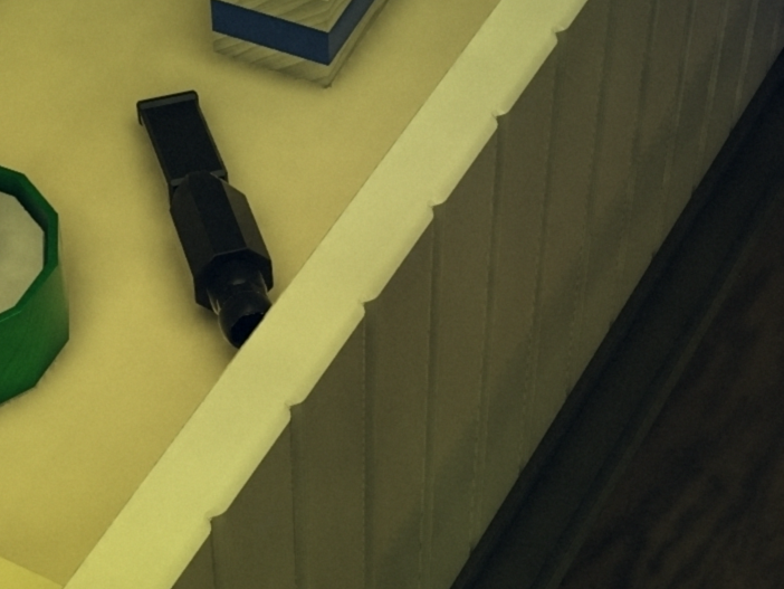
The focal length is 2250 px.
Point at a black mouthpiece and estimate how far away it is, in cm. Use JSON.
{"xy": [213, 271], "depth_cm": 55.2}
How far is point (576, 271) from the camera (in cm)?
54.7
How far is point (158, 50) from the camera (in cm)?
63.4
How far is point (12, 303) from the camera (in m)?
0.54
